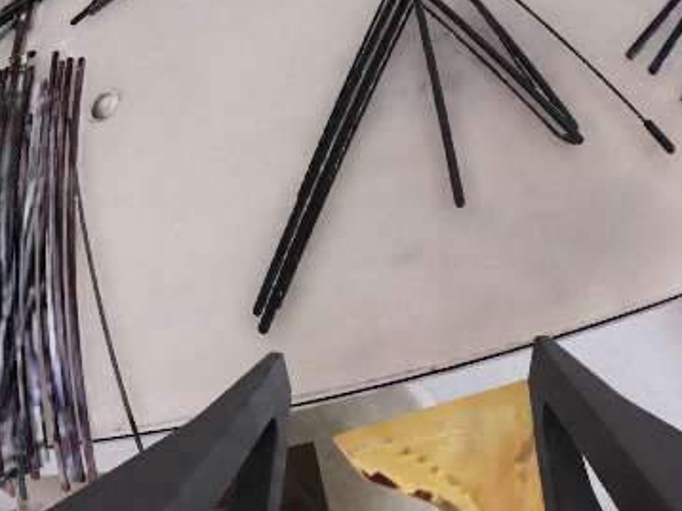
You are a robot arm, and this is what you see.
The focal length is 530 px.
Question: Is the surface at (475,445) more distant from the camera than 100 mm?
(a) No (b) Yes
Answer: b

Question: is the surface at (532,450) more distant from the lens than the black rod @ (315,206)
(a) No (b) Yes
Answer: b

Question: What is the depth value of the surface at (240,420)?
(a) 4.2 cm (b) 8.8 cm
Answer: b

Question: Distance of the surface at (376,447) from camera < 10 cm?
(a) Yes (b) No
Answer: b

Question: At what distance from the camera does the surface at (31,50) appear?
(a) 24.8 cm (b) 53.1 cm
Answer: a

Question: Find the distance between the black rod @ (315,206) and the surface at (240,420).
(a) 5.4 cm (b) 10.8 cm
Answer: b

